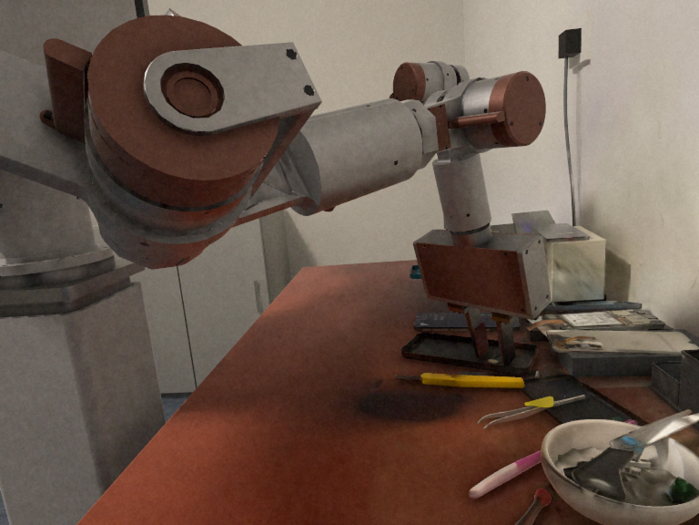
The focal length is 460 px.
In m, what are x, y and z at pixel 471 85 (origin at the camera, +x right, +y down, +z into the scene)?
(0.117, -0.170, 0.443)

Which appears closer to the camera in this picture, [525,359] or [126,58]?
[126,58]

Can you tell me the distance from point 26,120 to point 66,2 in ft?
1.171

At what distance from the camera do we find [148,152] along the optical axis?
0.172 meters

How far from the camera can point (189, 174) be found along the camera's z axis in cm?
17.7

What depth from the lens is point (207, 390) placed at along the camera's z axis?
0.590 m

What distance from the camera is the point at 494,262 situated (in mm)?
506

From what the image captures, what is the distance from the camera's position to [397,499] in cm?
36.7

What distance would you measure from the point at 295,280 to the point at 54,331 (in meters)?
0.718

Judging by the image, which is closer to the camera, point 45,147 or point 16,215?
point 45,147

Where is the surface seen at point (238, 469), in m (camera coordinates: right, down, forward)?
(-0.102, 0.190, 0.422)

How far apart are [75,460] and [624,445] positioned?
0.539 metres

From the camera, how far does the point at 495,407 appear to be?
1.610 feet

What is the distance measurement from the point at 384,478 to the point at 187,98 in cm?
34.0

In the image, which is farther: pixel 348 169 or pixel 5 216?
pixel 5 216

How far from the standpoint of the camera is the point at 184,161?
0.177 m

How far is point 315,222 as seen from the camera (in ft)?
8.023
